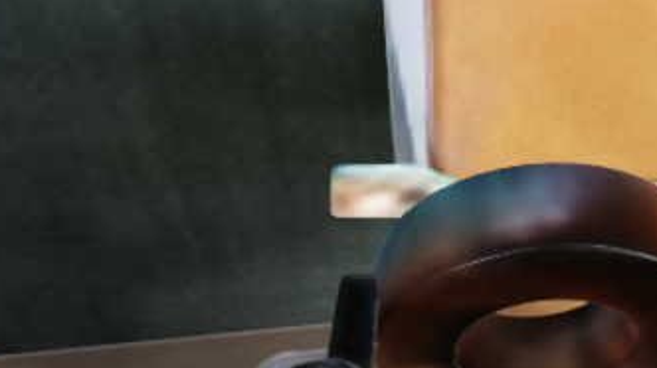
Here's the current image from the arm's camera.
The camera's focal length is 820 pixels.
If I'm looking through this camera, how far away is the tape roll at pixel (596, 260)?
A) 7.2 cm B) 12.8 cm
-> B
Depth to the point at (155, 313), please.
A) 119.8 cm B) 59.8 cm
-> A
The point at (564, 232) — depth?
A) 24.2 cm B) 12.8 cm
-> B
Has the point at (169, 293) got more than 300 cm of space between it and the camera?
A) No B) Yes
-> A
Along the viewing direction, how far away is the point at (547, 228)?
A) 39.9 cm B) 7.3 cm C) 12.9 cm D) 22.7 cm
-> C
For my depth test, please say which of the point at (444, 212) and the point at (303, 315) is the farther object.
A) the point at (444, 212) B) the point at (303, 315)
-> B
What's the straight distance from the tape roll at pixel (596, 260) over to the point at (169, 293)?
A) 108.3 cm B) 65.7 cm
-> A
